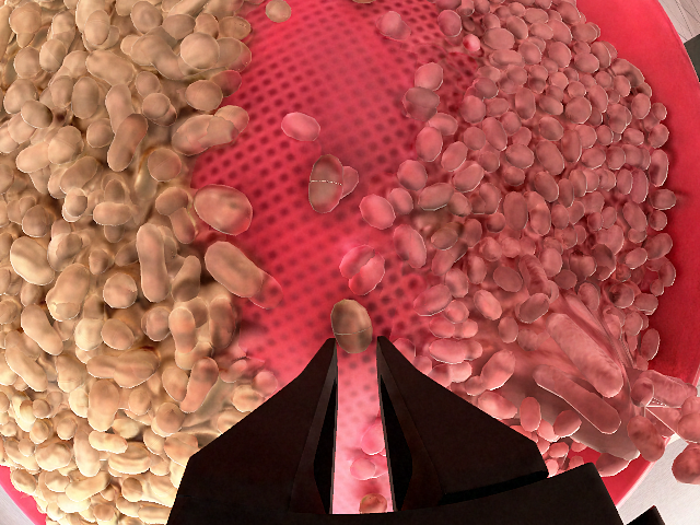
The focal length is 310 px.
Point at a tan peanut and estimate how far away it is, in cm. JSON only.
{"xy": [347, 318], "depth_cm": 10.0}
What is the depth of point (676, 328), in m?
0.080
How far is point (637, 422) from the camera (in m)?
0.040
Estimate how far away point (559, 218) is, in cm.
9.9
